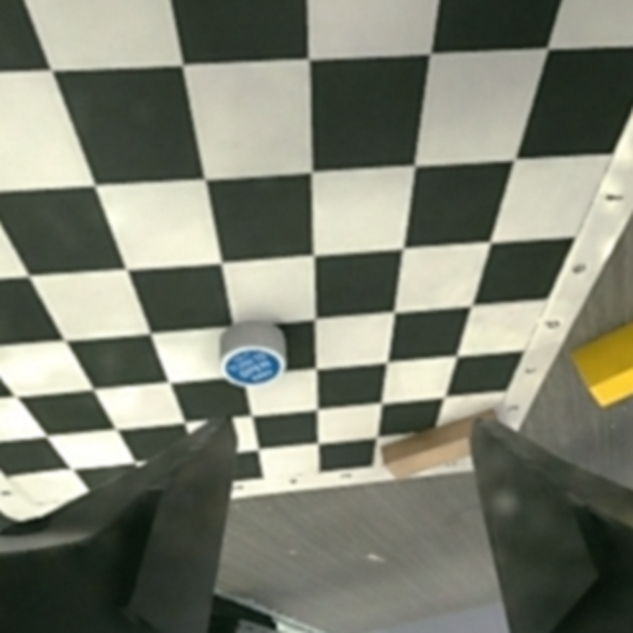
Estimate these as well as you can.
depth check: the tan wooden block at x=449, y=439 vs the surface at x=123, y=606, which is farther the tan wooden block at x=449, y=439
how far apart the tan wooden block at x=449, y=439 and the surface at x=321, y=276
(in millimeters) around 147 mm
Tell me if the surface at x=317, y=612 is beyond 920 mm from the camera. (Y/N) N
Report the depth value at the surface at x=424, y=235. (in millimeters) around 223 mm
Depth estimate for the surface at x=321, y=276, please. (in millimeters) around 233 mm
Figure out the depth difference between the surface at x=144, y=127 and the closer surface at x=534, y=523
(in millimeters) around 83 mm
The surface at x=377, y=457 — depth in millimeters? around 351 mm
Using depth, how far is the surface at x=144, y=127 from the surface at x=317, y=612 in millimeters? around 601 mm
